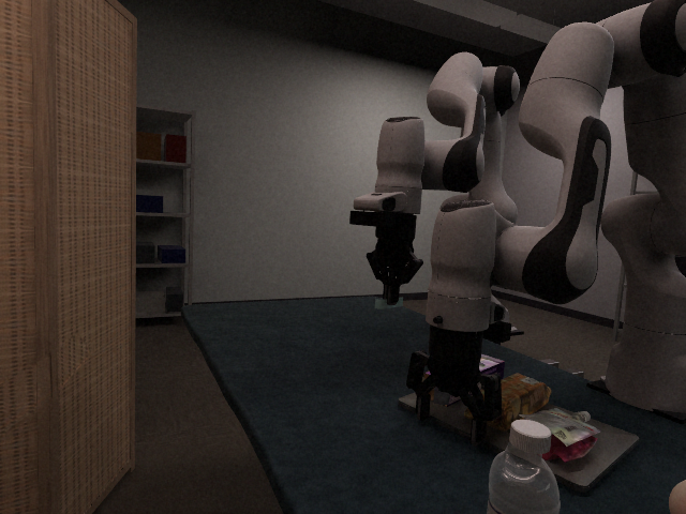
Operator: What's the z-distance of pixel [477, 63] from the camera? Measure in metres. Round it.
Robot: 1.02 m
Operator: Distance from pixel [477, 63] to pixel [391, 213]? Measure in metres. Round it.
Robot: 0.50 m
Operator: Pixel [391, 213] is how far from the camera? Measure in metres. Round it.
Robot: 0.77 m
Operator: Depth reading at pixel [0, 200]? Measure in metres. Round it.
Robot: 1.13 m
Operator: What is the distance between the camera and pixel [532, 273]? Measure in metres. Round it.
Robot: 0.57 m
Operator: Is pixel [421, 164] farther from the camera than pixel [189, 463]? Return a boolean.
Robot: false
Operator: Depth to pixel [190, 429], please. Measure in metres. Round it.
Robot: 2.10 m
